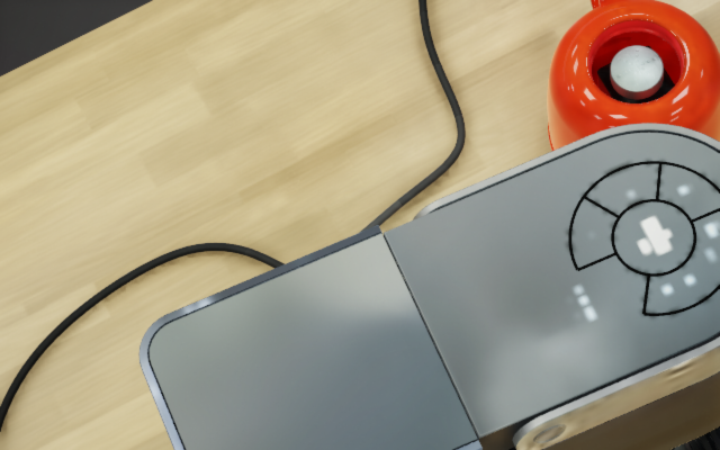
Between the point at (578,241) and the point at (425,28), the lens is nearest to the point at (578,241).
Between the point at (599,407) and the black power cord at (152,263), the lens is nearest to the point at (599,407).
Between the point at (19,299) and the point at (224,299), the lens is nearest to the point at (224,299).
Between the point at (216,188) and the point at (315,272), the lens is nearest to the point at (315,272).
The real-world distance between the point at (425,28) and the black power cord at (152,263) is approximately 0.7 feet.
